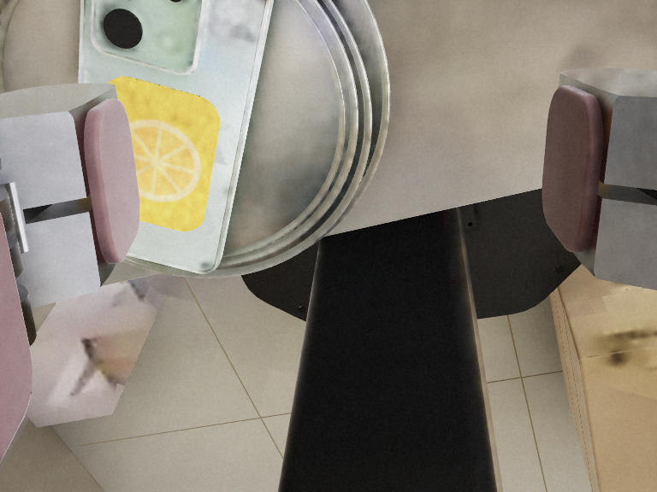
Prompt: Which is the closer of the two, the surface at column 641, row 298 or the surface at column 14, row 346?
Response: the surface at column 14, row 346

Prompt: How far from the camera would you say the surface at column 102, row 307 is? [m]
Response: approx. 1.326 m

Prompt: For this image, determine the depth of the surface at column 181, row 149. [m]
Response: approx. 0.309 m

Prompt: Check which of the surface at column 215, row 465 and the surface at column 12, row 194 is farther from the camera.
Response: the surface at column 215, row 465

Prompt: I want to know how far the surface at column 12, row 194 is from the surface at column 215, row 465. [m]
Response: approx. 1.668 m

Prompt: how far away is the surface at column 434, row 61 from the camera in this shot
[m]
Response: approx. 0.346 m

